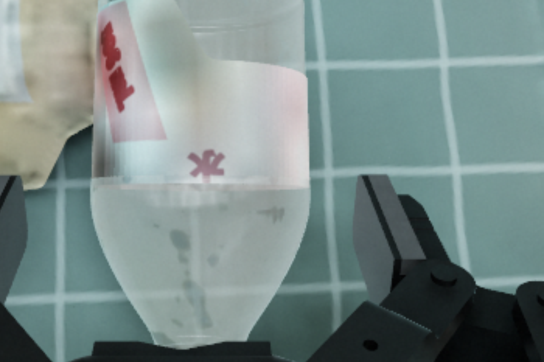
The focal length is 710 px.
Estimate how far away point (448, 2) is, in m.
0.259
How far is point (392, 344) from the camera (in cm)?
11.5
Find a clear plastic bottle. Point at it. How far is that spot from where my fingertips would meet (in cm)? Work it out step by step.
Where the fingertips would meet: at (190, 193), depth ≈ 18.9 cm
Clear plastic bottle: at (202, 80), depth ≈ 18.7 cm
Ahead = object depth - fingertip depth = 18.7 - 18.9 = -0.2 cm
Right of the fingertips ≈ 0.3 cm
Down from the fingertips ≈ -3.0 cm
Straight-line distance = sqrt(ahead^2 + right^2 + down^2) = sqrt((-0.2)^2 + 0.3^2 + (-3.0)^2) = 3.0 cm
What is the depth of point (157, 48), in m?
0.191
